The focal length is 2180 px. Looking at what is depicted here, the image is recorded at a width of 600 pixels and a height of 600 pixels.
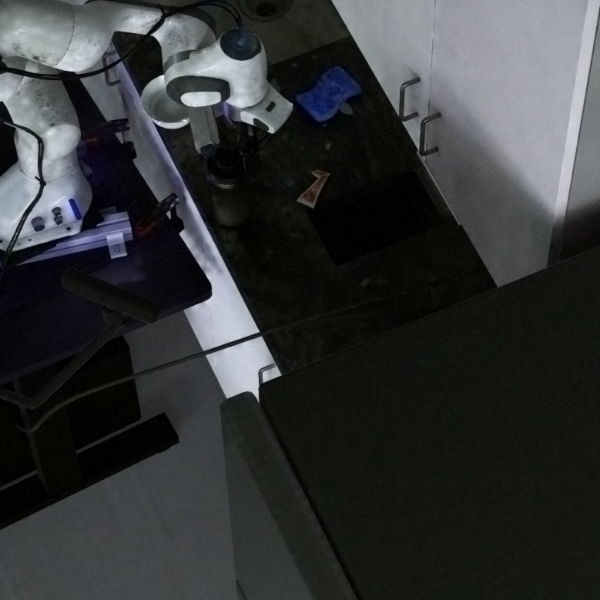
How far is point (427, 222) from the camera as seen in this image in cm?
444.9

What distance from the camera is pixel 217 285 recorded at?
14.353 feet

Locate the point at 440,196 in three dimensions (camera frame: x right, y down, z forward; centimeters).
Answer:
(26.8, -19.9, 417.1)

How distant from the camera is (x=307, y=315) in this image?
13.267ft

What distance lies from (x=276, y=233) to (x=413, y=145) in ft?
1.092

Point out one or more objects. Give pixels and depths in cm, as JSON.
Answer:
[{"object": "black cylindrical canister", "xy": [229, 199], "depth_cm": 405.6}, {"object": "cabinet door", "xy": [517, 61], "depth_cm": 303.5}]

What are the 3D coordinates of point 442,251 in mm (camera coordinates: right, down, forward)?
(268, -91, 4109)

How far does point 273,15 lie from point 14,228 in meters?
0.795

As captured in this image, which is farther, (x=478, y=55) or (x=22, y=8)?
(x=22, y=8)

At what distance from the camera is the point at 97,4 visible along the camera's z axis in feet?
12.084

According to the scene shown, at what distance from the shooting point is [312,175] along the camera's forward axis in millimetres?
4200

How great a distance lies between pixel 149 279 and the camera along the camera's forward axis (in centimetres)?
422.4

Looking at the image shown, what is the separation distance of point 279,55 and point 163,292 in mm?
625

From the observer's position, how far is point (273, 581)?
307.9 cm

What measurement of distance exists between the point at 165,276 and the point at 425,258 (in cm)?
51.2

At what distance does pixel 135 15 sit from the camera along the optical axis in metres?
3.739

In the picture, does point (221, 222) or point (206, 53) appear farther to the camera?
point (221, 222)

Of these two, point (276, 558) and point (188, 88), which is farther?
point (188, 88)
